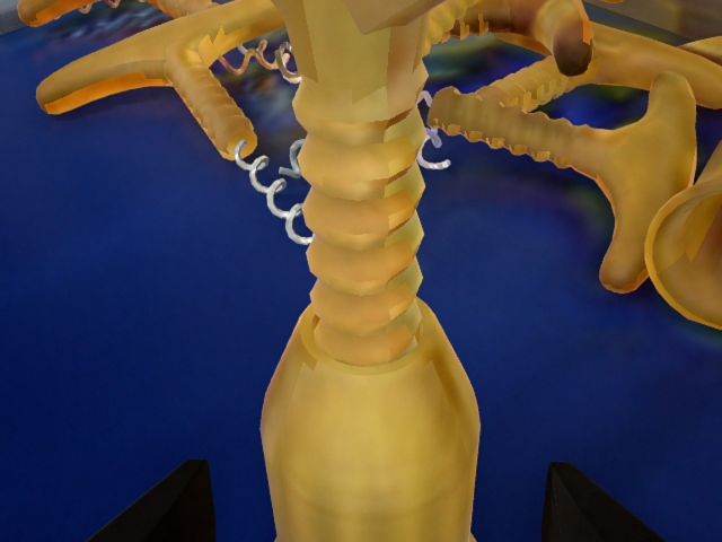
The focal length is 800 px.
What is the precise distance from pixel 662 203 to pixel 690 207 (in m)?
0.019

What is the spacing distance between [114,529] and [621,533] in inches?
2.15

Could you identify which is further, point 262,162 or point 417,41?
point 262,162

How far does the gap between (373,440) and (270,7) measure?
191 mm

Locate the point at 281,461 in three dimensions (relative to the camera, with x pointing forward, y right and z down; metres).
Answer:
(0.090, -0.009, 0.021)

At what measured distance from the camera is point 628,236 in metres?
0.167

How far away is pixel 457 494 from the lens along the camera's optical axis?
9.2 cm

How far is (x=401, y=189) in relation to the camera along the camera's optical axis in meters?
0.072

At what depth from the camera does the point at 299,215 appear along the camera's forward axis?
191 millimetres

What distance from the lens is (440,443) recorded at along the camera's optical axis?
0.087 metres

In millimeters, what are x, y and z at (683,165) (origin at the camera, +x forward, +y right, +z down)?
(185, 75, -24)

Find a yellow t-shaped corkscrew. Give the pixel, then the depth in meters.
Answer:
(351, 84), 0.063 meters

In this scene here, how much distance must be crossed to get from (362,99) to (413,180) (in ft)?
0.038

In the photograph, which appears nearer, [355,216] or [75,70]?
[355,216]

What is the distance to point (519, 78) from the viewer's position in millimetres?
218

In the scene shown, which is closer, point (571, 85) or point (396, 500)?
point (396, 500)

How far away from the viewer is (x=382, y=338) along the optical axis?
3.22 inches

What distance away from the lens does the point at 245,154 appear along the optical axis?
21.1 centimetres
